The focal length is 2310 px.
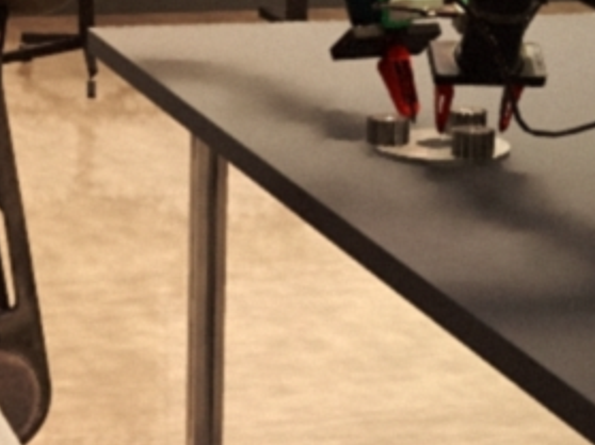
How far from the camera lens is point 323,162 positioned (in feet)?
7.384

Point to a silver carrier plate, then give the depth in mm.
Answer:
[399,154], 2260 mm

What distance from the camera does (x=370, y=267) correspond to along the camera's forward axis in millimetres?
1987

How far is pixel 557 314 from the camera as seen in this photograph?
1784 millimetres

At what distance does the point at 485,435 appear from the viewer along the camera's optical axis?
4.121 meters

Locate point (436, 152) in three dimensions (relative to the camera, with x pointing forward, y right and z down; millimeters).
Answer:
(2273, 136, -69)

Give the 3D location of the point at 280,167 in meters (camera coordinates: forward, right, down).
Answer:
(2.229, -0.016, -0.053)

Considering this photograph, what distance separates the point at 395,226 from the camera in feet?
6.641

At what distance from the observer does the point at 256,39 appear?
288.4 cm

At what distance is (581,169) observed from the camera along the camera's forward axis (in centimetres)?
225.5

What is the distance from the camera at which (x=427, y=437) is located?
13.457 ft
